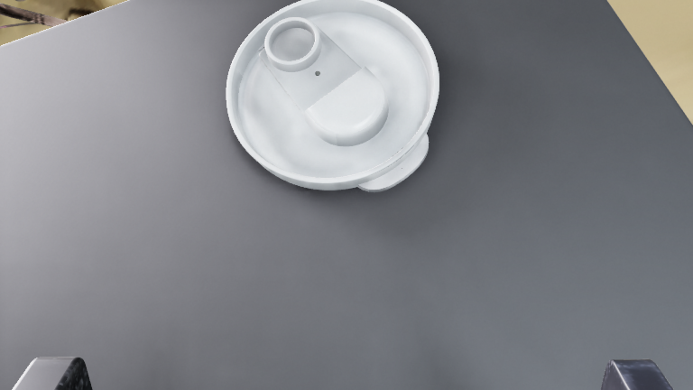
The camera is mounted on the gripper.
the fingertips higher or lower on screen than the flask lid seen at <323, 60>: lower
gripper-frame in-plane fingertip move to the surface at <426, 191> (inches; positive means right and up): 1.2, -0.9
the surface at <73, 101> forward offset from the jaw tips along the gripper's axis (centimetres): 17.9
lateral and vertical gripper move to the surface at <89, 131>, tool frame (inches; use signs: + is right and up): -4.7, -0.7
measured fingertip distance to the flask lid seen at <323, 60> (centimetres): 15.2
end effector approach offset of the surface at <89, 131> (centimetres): 16.2
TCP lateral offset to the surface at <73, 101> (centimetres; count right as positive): -13.2
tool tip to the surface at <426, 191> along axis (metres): 0.109
